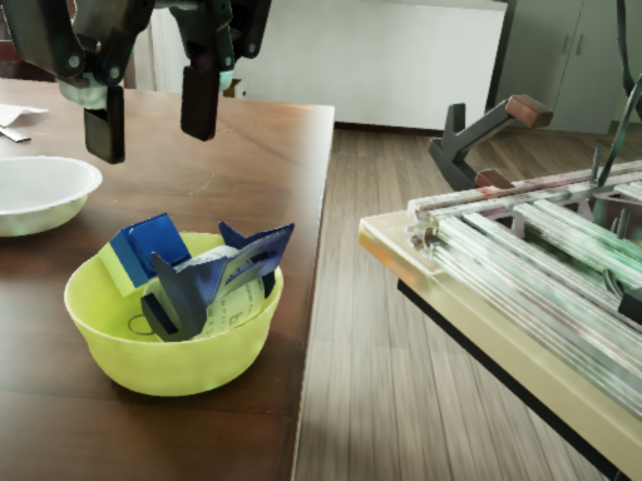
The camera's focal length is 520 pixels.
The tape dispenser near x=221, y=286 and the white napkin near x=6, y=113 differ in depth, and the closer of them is the tape dispenser.
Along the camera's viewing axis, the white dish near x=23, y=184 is 0.49 metres out.
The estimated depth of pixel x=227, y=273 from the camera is 0.26 metres.
